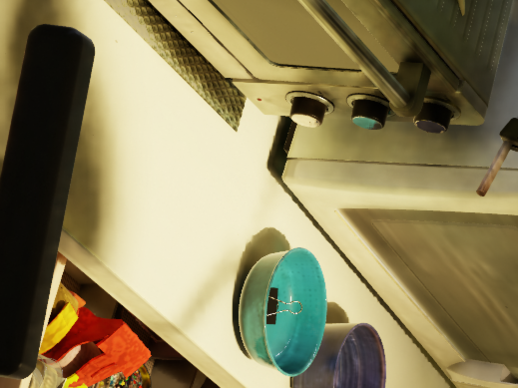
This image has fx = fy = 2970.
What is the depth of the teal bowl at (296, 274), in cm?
267.8
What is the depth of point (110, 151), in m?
2.476
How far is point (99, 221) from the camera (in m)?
2.465
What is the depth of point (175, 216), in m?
2.573
